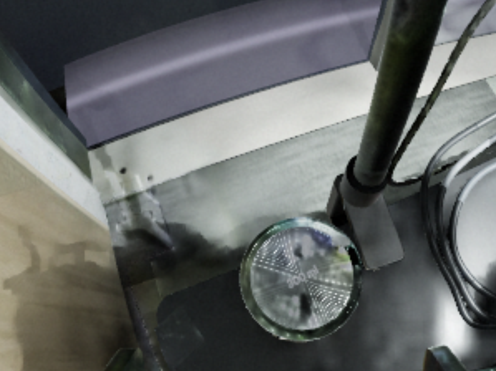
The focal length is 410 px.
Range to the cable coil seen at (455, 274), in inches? 9.7 inches
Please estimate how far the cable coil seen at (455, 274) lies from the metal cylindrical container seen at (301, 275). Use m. 0.119 meters
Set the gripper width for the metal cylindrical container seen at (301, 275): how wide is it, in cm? 5.9 centimeters
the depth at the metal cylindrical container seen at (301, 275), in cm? 19.4 centimeters
